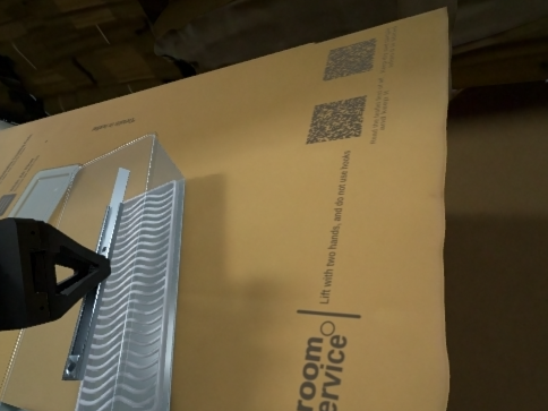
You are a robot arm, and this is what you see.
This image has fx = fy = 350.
How much distance separates the camera from the silver box cutter at (82, 331)? (Unit: m) 0.281
How much distance separates the camera from the surface at (181, 45)? (Unit: m) 1.354
How much distance separates the camera from the surface at (28, 314)? (Unit: m) 0.194
How much distance separates the camera from the surface at (236, 194)? (Unit: m) 0.365
How much distance separates the camera from the surface at (221, 385)? (Unit: m) 0.246
How much distance separates the camera from the surface at (80, 46)? (Unit: m) 1.579
Which is at a greater distance from the camera, the surface at (267, 49) or the surface at (150, 48)? surface at (150, 48)
I'm wondering how far the surface at (28, 314) is from the silver box cutter at (82, 331). (Unit: m) 0.100
